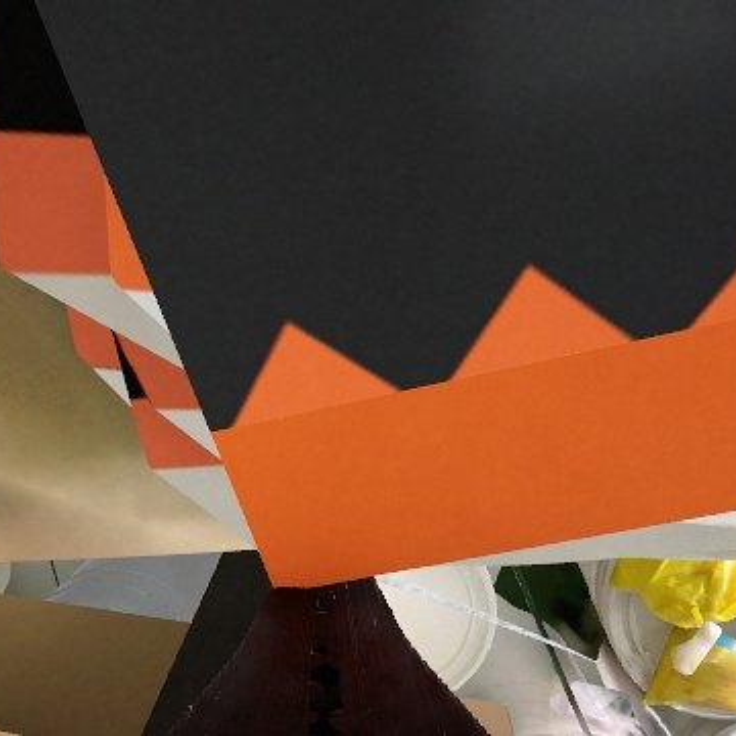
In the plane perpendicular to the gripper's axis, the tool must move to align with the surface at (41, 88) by 4.5 centimeters to the left and 6.3 centimeters up.
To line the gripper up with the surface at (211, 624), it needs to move 6.2 centimeters to the left.
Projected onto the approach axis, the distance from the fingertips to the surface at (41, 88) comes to 3.9 centimeters.
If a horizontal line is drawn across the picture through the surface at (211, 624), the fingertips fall above it.
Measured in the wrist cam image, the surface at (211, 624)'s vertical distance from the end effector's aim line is 21.2 centimeters down.
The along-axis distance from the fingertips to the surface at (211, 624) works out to 15.3 centimeters.
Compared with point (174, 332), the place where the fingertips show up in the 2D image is lower.
